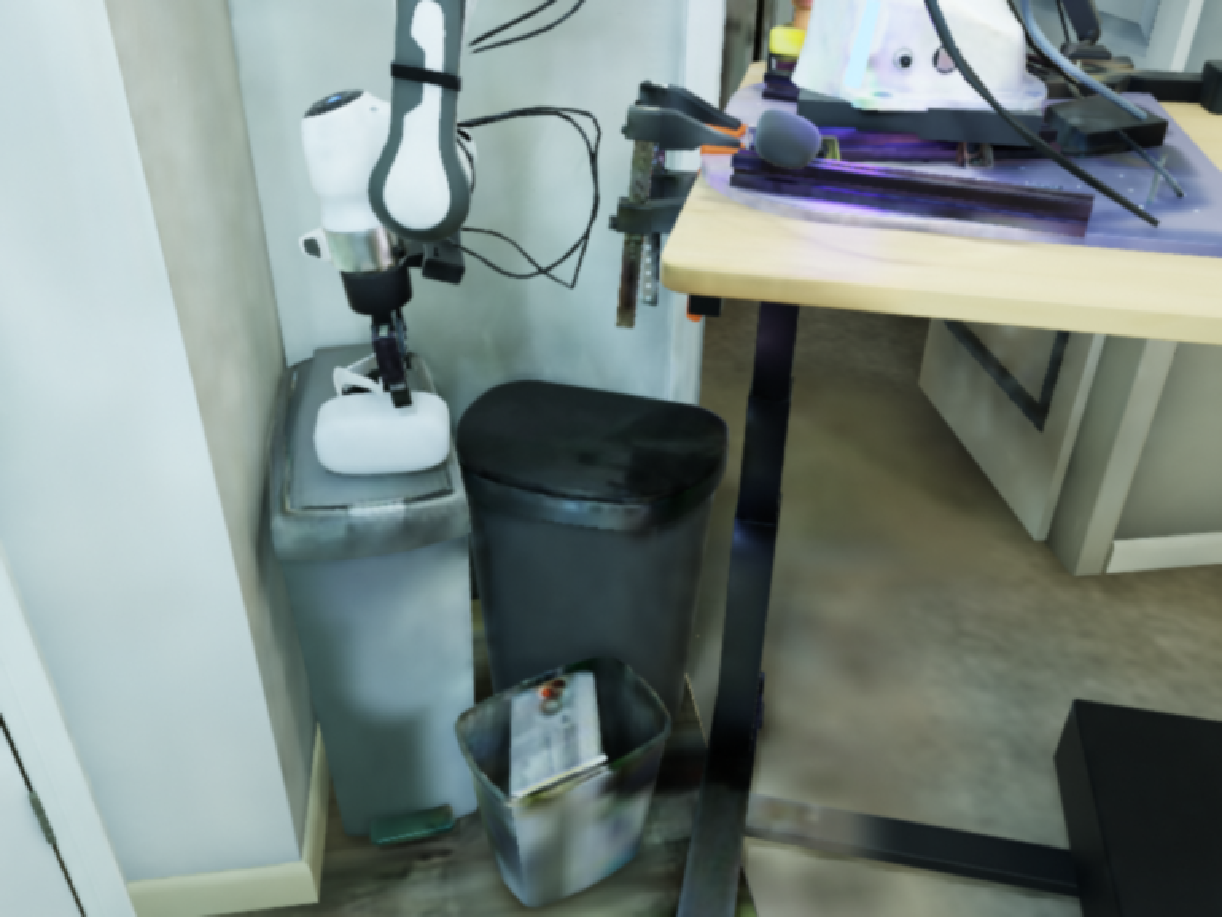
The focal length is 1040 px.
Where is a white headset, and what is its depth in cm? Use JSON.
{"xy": [377, 441], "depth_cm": 126.8}
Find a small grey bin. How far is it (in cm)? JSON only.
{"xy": [578, 850], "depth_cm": 144.1}
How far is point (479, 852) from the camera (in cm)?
156.3
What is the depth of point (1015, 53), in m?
0.878
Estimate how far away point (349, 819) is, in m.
1.554
